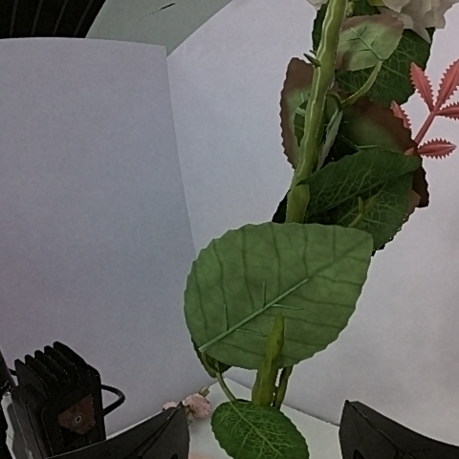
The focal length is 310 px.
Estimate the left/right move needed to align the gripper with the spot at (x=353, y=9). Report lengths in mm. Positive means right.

30

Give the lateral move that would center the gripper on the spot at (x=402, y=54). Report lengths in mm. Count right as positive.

50

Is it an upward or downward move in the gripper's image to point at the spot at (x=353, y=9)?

up

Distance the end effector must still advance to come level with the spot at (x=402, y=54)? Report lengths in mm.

26

